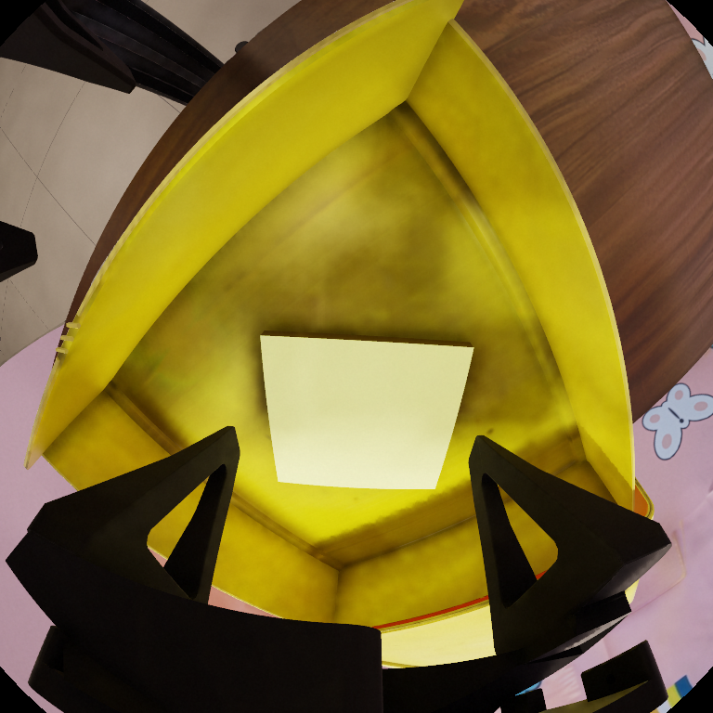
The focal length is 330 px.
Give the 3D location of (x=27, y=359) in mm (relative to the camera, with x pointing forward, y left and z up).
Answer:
(339, 540, -5)

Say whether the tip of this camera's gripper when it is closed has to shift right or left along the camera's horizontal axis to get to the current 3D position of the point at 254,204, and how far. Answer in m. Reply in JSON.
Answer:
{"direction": "left", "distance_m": 0.029}

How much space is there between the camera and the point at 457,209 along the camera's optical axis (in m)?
0.096

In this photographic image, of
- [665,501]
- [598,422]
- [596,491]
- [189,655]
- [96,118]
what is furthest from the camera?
[96,118]

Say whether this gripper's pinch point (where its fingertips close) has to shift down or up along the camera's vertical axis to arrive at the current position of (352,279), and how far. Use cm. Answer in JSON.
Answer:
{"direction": "up", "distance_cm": 5.9}

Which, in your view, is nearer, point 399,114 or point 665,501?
point 399,114

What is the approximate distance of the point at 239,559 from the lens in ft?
0.467

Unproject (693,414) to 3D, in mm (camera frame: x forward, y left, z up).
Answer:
(258, -442, -76)

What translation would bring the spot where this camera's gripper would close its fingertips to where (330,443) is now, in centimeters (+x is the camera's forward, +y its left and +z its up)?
(1.9, 1.1, -0.4)

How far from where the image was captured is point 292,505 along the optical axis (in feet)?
0.540

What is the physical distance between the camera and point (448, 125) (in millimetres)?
68

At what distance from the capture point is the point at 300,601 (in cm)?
15.4

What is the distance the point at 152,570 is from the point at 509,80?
0.343 metres

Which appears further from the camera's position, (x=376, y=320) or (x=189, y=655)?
(x=376, y=320)

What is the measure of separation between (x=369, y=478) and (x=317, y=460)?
26 mm

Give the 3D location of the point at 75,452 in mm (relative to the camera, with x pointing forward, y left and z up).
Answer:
(100, 123, -42)

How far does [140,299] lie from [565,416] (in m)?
0.172

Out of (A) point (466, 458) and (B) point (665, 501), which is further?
(B) point (665, 501)

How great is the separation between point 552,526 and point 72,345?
0.114 meters

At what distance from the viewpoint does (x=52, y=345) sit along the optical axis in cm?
39.5

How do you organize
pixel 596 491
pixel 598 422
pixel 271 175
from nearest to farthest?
pixel 271 175 < pixel 598 422 < pixel 596 491

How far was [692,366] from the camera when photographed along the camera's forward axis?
0.941 feet

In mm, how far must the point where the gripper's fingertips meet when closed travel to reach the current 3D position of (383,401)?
21

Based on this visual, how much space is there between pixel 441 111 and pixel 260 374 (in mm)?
111

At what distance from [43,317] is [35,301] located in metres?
0.095

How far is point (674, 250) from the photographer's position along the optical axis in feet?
0.730

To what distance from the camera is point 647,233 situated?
220mm
